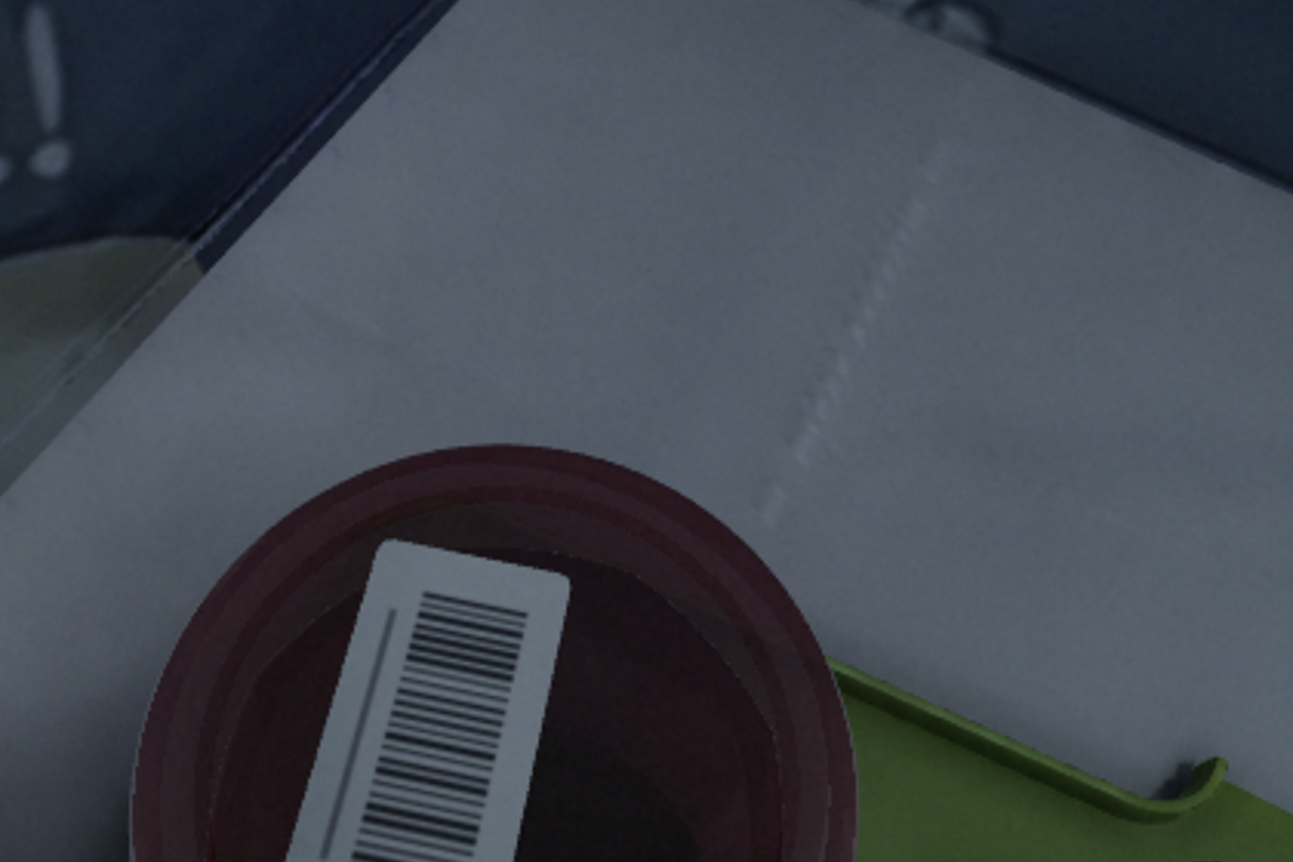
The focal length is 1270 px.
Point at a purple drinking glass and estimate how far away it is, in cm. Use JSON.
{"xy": [386, 832], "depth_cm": 8.9}
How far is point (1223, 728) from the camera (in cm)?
22.9
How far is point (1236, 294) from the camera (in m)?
0.277
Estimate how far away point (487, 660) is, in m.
0.096
